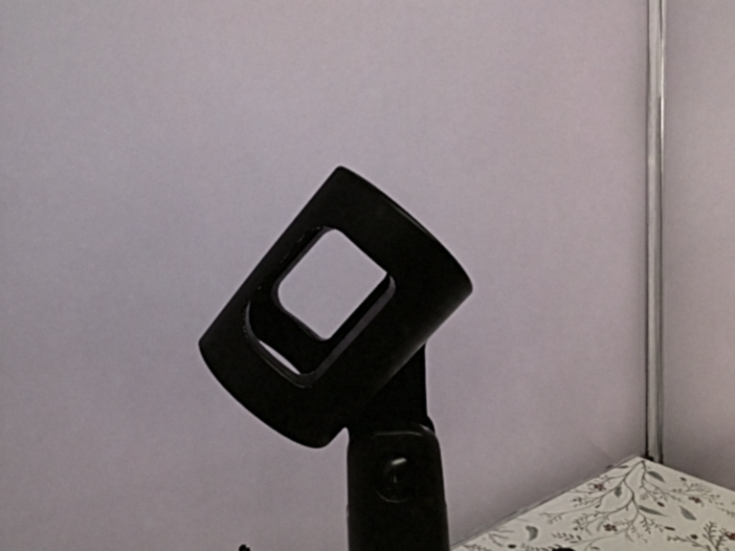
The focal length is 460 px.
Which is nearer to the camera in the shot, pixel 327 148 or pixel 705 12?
pixel 327 148

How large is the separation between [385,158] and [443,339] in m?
0.211

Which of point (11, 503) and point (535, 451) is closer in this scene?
point (11, 503)

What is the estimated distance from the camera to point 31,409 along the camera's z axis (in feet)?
1.094

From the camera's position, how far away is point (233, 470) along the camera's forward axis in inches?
16.12

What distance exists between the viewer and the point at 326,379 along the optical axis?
0.270 ft

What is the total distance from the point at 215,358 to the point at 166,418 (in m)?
0.341

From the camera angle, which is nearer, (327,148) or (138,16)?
(138,16)

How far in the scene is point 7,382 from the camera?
32.6cm

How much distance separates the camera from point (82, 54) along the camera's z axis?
342mm

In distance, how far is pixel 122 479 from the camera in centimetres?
36.5

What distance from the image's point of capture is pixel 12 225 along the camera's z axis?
324 mm

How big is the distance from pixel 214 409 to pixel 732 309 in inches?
27.63

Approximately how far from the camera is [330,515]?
461 millimetres

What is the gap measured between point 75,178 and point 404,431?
0.350 metres

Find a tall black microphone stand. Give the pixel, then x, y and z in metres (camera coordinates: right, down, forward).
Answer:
(346, 391), at (-0.004, 0.021, 0.085)

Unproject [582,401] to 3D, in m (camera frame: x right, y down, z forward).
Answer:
(0.307, 0.180, 0.659)

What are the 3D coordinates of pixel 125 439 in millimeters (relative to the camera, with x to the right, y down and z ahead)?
(-191, 130, 365)
